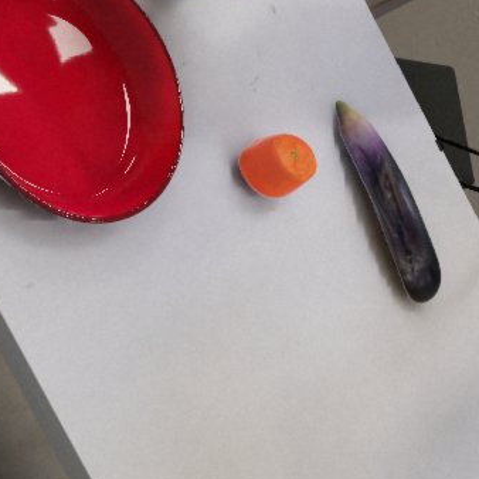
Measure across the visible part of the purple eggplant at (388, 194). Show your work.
Physical span ≈ 19.3 cm
Endpoints: (354, 110), (432, 298)
Span in pixels = √((432 − 354)² + (298 − 110)²) = 204 px
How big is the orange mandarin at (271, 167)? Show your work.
Physical span ≈ 6.5 cm
Endpoints: (250, 185), (304, 141)
Span in pixels = √((304 − 250)² + (185 − 141)²) = 70 px
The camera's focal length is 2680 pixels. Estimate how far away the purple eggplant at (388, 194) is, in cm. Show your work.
Depth = focal length × physical span ÷ span in pixels = 2680 × 19.3 ÷ 204 = 253.5 cm
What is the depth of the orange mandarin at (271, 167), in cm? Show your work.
Depth = focal length × physical span ÷ span in pixels = 2680 × 6.5 ÷ 70 = 248.9 cm
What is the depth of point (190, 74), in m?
2.44
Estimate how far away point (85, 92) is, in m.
2.34
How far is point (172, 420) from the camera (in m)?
2.31
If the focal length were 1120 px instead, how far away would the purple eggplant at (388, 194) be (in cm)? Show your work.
Depth = focal length × physical span ÷ span in pixels = 1120 × 19.3 ÷ 204 = 106.0 cm
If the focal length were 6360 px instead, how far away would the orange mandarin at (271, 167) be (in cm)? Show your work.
Depth = focal length × physical span ÷ span in pixels = 6360 × 6.5 ÷ 70 = 590.6 cm
